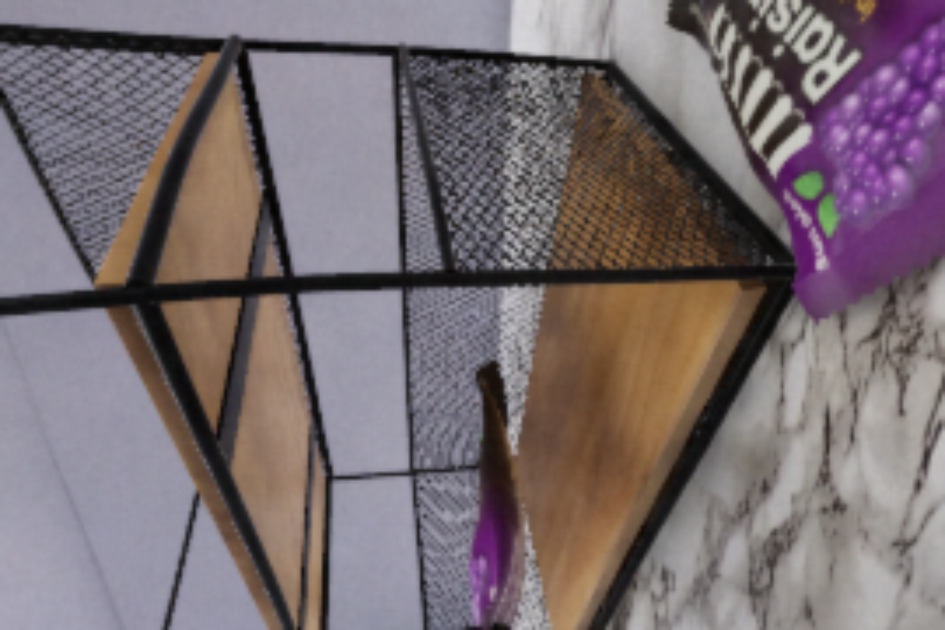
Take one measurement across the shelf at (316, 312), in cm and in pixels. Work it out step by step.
Physical span ~ 33.7 cm
Edges: (1, 24), (624, 594)
Apparent span = sqrt((624 - 1)**2 + (594 - 24)**2) = 844 px
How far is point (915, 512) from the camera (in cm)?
12.4
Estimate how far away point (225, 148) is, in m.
0.20
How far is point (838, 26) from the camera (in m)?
0.12
